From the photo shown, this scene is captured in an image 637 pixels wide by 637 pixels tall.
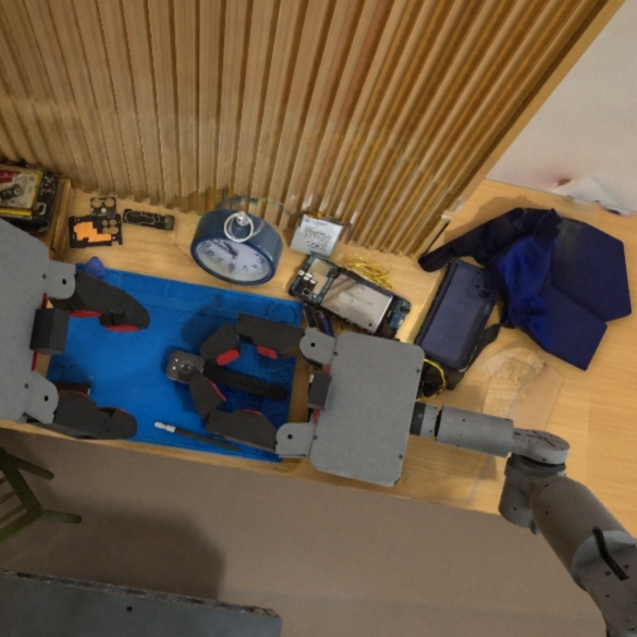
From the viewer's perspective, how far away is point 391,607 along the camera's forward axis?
1.67 m

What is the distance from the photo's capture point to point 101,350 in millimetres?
981

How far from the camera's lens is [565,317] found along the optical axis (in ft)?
3.49

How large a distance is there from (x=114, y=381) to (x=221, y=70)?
43.6 centimetres

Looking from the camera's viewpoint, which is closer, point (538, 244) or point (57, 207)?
point (57, 207)

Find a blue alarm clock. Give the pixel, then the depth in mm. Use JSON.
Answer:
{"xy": [249, 240], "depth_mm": 929}

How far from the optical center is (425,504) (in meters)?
1.75

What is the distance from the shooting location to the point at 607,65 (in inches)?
34.22

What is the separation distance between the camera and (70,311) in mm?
800

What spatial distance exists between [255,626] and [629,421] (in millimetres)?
691

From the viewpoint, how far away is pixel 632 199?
3.754 ft

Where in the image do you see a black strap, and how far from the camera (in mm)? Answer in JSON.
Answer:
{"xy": [207, 370], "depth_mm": 976}

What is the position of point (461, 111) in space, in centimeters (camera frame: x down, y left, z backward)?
(-20.7, -14.2, -74.1)

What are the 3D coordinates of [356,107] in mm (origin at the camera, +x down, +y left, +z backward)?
(-217, -39, -761)

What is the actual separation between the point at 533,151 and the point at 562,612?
1171 millimetres

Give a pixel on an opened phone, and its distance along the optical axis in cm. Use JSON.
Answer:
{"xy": [330, 298], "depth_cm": 104.5}

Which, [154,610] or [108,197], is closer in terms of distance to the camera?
[108,197]

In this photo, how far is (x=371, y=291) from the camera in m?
1.06

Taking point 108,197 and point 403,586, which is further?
point 403,586

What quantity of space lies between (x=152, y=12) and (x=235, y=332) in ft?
1.35
